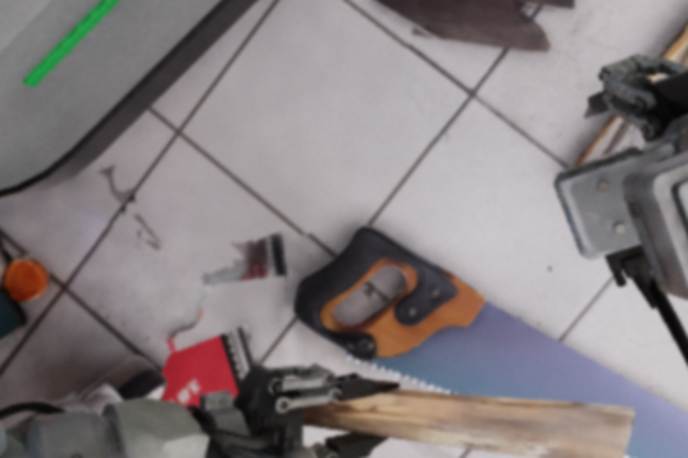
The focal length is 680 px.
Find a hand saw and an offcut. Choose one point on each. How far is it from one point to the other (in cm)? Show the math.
Hand saw: pixel (408, 327), depth ≈ 60.6 cm
Offcut: pixel (583, 423), depth ≈ 46.8 cm
Offset in the image plane ≈ 12.1 cm
Depth offset = 60.6 − 46.8 = 13.8 cm
Distance = √(offset in the image plane² + depth offset²) = √(12.1² + 13.8²) = 18.4 cm
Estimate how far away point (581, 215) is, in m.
0.304
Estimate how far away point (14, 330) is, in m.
0.659
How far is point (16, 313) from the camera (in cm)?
66.0
